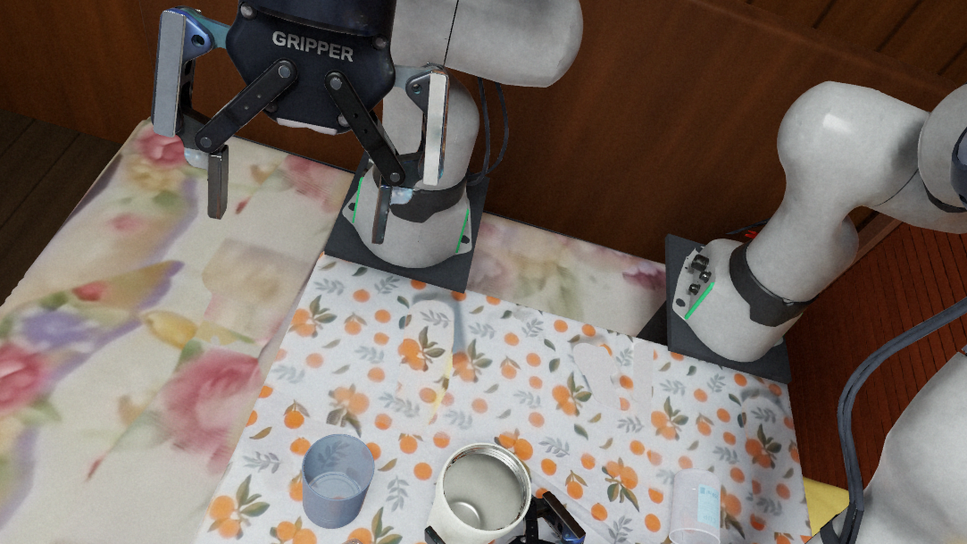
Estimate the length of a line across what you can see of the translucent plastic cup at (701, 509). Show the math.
Actual size ≈ 5.5 cm
Endpoints: (671, 509), (720, 509)
Size in the image = 720 − 671 = 49 px
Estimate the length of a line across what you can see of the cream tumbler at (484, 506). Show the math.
Actual size ≈ 8.5 cm
Endpoints: (443, 465), (510, 531)
Size in the image = √((510 − 443)² + (531 − 465)²) = 94 px
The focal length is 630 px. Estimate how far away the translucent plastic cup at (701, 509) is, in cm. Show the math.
Distance from the camera = focal length × actual size / size in the image = 630 × 5.5 / 49 = 70.7 cm
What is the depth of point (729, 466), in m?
0.837
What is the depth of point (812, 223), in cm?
73.0
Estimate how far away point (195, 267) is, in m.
1.079
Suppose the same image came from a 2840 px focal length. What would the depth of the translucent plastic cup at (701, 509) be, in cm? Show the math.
Distance from the camera = focal length × actual size / size in the image = 2840 × 5.5 / 49 = 318.8 cm
